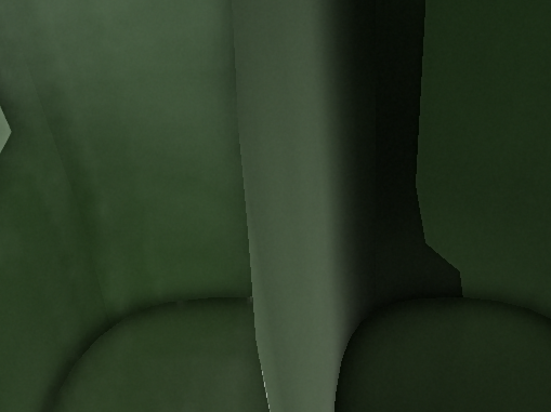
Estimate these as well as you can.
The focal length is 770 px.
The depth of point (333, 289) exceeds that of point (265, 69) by 3.1 centimetres.
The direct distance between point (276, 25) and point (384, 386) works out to 4.0 centimetres.
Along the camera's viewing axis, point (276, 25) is 2.6 centimetres out.
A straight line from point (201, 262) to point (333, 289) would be 1.5 centimetres long.
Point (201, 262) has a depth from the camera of 6.5 centimetres.
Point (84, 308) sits 6.4 centimetres from the camera.
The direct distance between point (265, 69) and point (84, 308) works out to 4.5 centimetres.
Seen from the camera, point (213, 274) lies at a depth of 6.6 centimetres.
